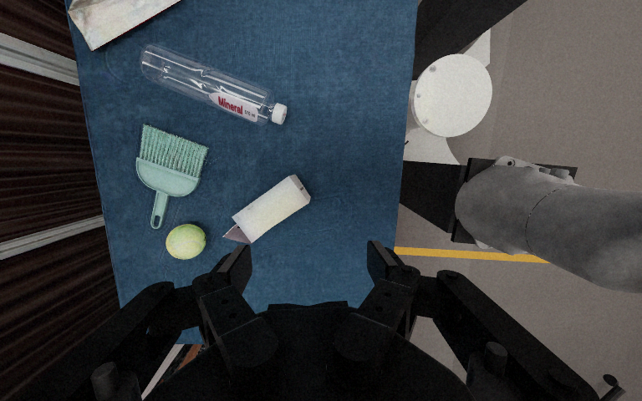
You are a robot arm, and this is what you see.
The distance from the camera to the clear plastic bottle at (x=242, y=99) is 35.2 cm.
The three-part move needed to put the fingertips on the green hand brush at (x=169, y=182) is 27.5 cm left, 1.2 cm up and 30.3 cm forward.
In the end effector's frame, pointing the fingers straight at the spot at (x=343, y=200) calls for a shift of 6.7 cm right and 2.6 cm down.
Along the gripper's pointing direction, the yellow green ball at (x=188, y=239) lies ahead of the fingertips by 25.1 cm.
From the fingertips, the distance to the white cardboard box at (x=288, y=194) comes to 23.9 cm.
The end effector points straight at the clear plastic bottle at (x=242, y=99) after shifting 10.5 cm left and 15.0 cm up.
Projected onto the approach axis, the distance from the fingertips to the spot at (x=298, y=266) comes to 29.6 cm.
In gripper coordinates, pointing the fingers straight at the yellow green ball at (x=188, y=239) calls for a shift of 22.3 cm left and 8.6 cm down.
